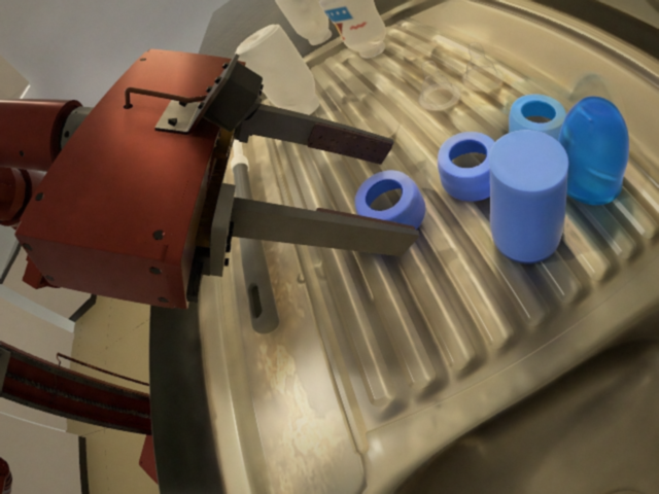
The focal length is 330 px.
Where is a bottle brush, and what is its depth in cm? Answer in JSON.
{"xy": [257, 271], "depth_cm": 22.4}
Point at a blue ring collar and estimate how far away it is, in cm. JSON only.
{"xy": [414, 204], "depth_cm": 18.7}
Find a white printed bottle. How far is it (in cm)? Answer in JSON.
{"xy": [363, 15], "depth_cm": 28.5}
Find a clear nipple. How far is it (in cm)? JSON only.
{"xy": [443, 96], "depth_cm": 23.5}
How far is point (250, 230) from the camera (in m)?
0.148
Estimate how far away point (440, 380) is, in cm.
15.1
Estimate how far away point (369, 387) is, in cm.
16.4
